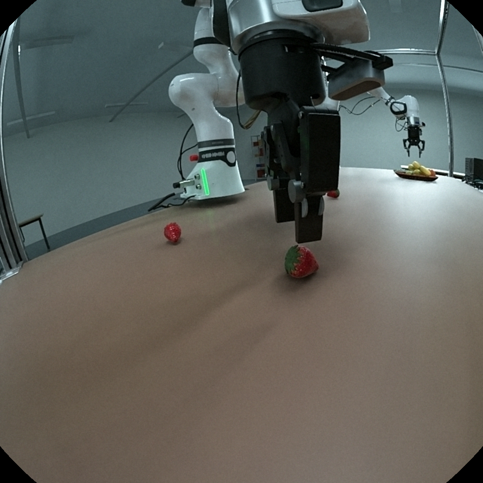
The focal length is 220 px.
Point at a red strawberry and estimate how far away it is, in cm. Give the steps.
Location: (297, 261)
Edge pixels: (291, 246), (306, 275)
Size in pixels = √((306 - 291)² + (275 - 246)²) = 33 px
Physical size ≈ 3.4 cm
Distance from the camera = focal length · physical size / size in pixels = 220 · 3.4 / 33 = 22.7 cm
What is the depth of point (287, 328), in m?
0.159
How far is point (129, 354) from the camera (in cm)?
14.1
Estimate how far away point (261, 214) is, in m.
0.480
